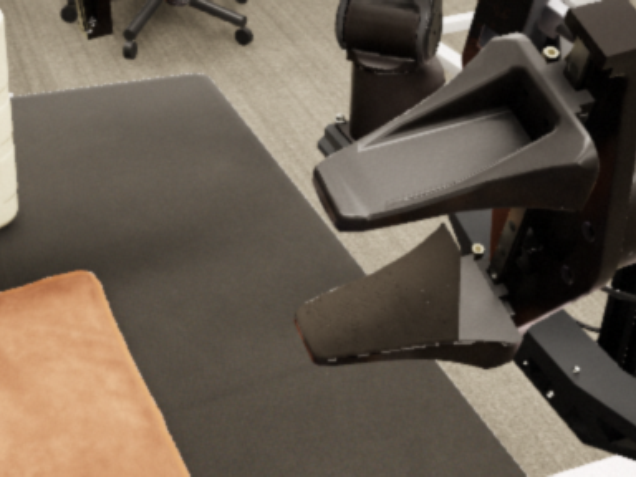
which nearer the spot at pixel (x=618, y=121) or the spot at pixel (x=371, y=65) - The spot at pixel (x=618, y=121).
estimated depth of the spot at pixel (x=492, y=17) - 36.9 centimeters.
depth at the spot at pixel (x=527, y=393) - 190.8 centimeters.
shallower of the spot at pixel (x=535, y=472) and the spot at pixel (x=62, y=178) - The spot at pixel (x=62, y=178).
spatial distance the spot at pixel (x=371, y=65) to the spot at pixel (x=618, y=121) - 73.2 centimeters.
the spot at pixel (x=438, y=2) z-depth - 98.3 centimeters.
